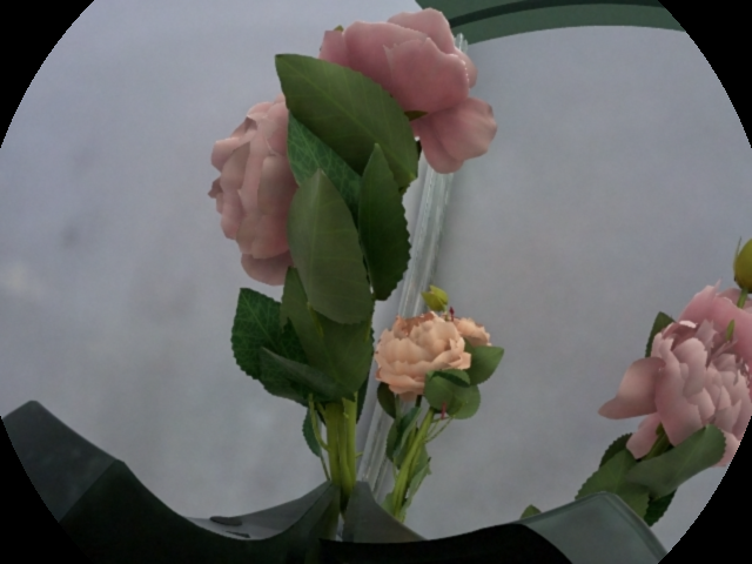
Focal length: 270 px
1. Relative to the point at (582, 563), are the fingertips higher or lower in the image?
higher
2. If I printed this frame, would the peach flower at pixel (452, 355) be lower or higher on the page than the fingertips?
higher
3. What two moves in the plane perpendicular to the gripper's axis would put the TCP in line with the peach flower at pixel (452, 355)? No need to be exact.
right 0.06 meters, then up 0.01 meters
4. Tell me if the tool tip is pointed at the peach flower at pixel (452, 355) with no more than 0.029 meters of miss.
no
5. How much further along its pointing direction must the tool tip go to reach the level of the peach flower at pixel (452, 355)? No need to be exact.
roughly 0.09 meters
